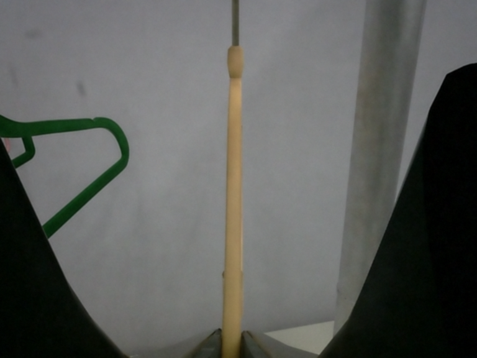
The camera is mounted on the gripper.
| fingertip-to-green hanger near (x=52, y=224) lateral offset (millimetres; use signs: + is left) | 148 |
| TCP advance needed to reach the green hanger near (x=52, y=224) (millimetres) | 175 |
